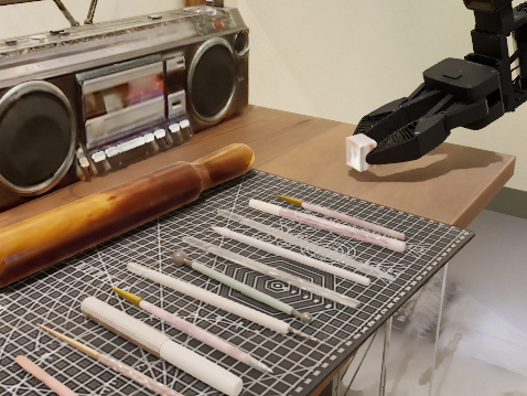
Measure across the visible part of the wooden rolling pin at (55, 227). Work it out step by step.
Real size ≈ 4.0 cm
Edges: (48, 210), (68, 257)
Size in the image = √((68 - 48)² + (257 - 210)²) = 51 px
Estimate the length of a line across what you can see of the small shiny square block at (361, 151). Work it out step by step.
Real size ≈ 4.1 cm
Edges: (361, 133), (361, 170)
Size in the image = 170 - 133 = 37 px
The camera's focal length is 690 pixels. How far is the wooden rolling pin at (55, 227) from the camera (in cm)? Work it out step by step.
Distance from the camera = focal length × real size / size in the image = 690 × 4.0 / 51 = 54.1 cm
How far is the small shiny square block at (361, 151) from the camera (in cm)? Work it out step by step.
Distance from the camera = focal length × real size / size in the image = 690 × 4.1 / 37 = 76.5 cm
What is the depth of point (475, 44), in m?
0.779
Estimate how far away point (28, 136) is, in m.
0.659
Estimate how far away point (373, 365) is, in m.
1.628
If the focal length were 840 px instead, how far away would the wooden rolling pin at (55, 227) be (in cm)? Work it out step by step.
Distance from the camera = focal length × real size / size in the image = 840 × 4.0 / 51 = 65.9 cm
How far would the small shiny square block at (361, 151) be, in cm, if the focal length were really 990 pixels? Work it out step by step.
Distance from the camera = focal length × real size / size in the image = 990 × 4.1 / 37 = 109.7 cm
